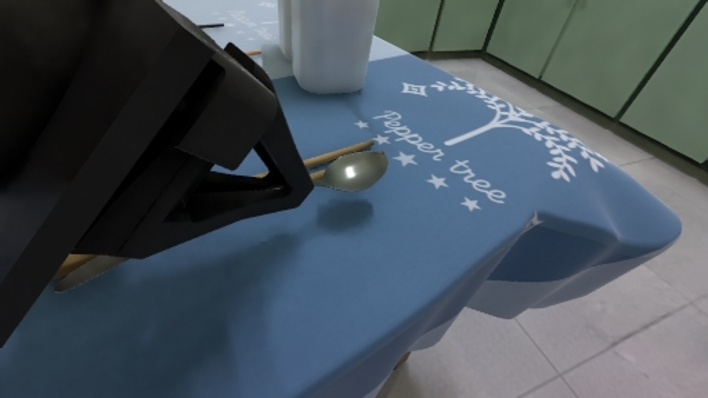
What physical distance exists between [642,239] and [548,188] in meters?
0.105

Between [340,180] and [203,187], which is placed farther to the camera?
[340,180]

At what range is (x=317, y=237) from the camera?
0.583ft

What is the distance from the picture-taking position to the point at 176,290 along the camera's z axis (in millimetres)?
146

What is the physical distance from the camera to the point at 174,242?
103 mm

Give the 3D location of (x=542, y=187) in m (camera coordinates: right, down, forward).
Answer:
(0.139, -0.009, 0.237)

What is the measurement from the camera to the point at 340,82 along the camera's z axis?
30.2 cm

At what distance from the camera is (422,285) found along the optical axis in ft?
0.534

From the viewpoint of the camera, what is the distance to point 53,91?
0.059 meters

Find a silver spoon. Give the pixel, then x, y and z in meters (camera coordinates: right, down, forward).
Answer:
(354,169), at (0.000, -0.017, 0.186)

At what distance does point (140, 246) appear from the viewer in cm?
9.1

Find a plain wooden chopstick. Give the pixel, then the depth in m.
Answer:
(333, 155), 0.228 m

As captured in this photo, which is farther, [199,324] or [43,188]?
[199,324]

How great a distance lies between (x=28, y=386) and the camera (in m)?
0.113

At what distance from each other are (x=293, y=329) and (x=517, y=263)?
0.683 ft

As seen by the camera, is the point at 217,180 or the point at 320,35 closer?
the point at 217,180

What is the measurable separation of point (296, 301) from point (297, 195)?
0.161 feet

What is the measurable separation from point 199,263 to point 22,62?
117 mm

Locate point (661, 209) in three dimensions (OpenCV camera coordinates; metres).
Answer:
(0.261, 0.009, 0.273)
